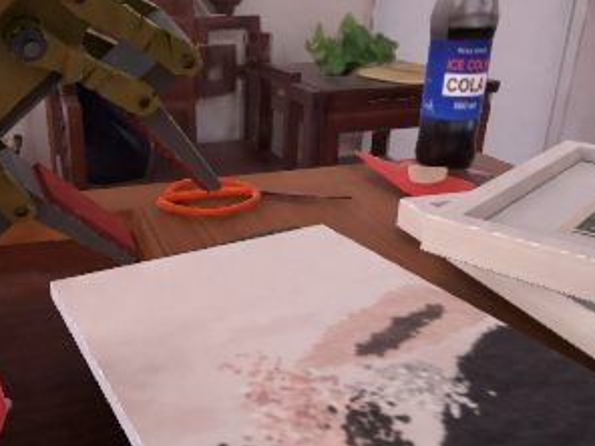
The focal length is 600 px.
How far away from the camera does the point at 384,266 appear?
0.40 metres

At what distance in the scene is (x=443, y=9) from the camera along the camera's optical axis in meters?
0.63

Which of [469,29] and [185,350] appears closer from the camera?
[185,350]

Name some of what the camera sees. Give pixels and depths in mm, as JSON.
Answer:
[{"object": "cola bottle", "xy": [455, 27], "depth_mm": 622}]

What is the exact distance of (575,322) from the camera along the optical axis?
1.156ft

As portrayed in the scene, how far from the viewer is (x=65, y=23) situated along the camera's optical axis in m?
0.17

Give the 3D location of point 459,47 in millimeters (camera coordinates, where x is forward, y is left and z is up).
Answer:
(628, -155, 173)

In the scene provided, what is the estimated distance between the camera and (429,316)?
34.2 cm

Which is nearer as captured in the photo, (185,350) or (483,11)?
(185,350)

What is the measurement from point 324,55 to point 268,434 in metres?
1.38

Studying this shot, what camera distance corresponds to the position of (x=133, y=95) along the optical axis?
0.638 ft

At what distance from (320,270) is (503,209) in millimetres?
138

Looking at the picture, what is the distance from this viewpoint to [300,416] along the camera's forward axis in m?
0.26

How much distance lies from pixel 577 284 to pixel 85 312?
264 millimetres

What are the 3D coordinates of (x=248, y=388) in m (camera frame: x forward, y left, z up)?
(0.270, 0.023, -0.075)

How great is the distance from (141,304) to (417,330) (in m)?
0.15

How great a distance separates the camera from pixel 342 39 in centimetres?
158.6
